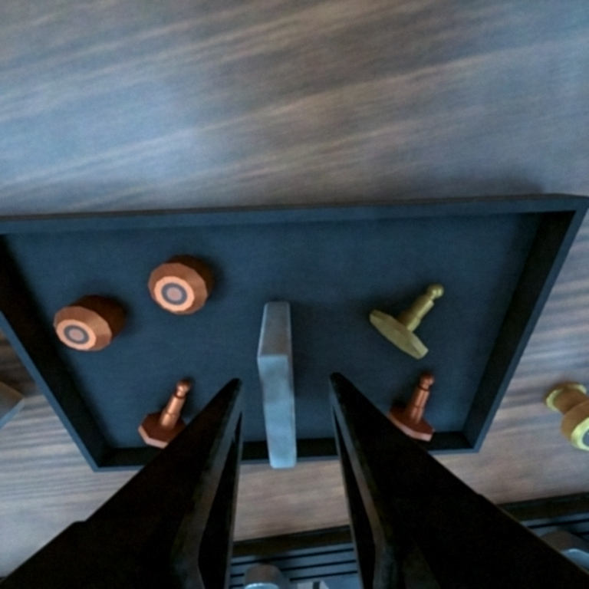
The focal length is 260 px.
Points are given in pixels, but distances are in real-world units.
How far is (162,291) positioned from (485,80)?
0.125 meters

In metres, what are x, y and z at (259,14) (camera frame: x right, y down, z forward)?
(-0.010, -0.079, 0.073)

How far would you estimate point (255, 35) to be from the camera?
75mm

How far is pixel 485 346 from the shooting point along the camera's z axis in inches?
4.84

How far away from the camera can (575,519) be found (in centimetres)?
18.3

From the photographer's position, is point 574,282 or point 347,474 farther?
point 574,282

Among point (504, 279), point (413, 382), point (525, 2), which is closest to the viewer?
point (525, 2)

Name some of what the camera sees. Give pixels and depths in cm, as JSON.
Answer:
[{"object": "copper-orange peg", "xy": [414, 412], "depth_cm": 12.6}, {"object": "octagonal disc peg", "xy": [413, 346], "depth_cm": 9.3}]

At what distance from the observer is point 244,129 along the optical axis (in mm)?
86

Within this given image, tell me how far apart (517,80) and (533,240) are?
0.055 m

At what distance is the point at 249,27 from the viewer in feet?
0.244

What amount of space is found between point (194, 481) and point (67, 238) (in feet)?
0.318

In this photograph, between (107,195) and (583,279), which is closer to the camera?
(107,195)

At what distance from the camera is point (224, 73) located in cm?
7.9

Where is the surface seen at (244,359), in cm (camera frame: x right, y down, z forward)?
(-2.4, 3.0, 12.2)

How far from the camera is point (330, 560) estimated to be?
8.06 inches

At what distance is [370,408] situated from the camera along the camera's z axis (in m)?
0.070

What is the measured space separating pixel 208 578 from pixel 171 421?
2.83 inches
